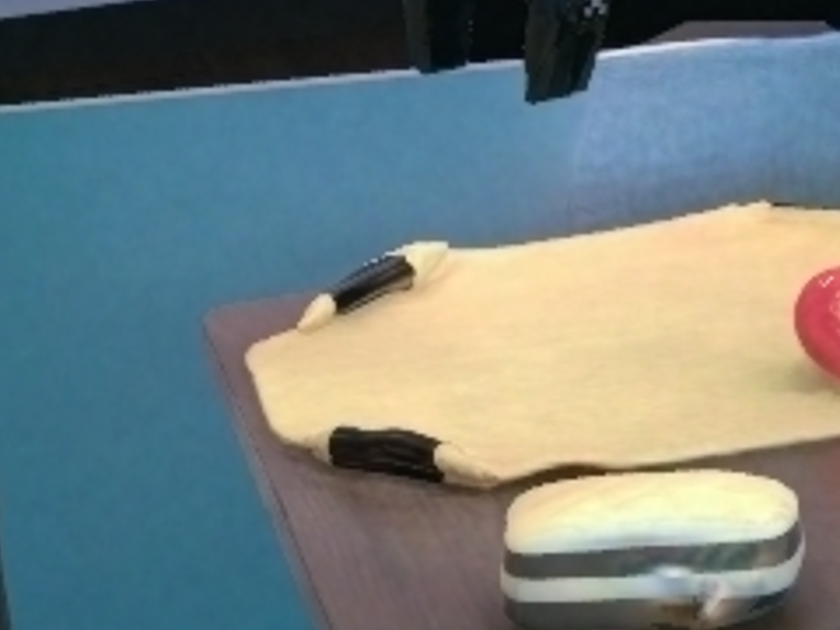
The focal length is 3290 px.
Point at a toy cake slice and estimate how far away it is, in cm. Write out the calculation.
Location: (663, 558)
Edge pixels: (504, 551), (804, 551)
Apparent size = 804 − 504 = 300 px
Actual size ≈ 9.1 cm
Depth = focal length × actual size / apparent size = 3290 × 9.1 / 300 = 99.8 cm
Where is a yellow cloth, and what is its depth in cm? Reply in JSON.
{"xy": [631, 309], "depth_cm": 132.0}
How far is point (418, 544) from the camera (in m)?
1.09
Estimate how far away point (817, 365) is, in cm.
122.7
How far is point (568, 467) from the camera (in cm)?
115.2
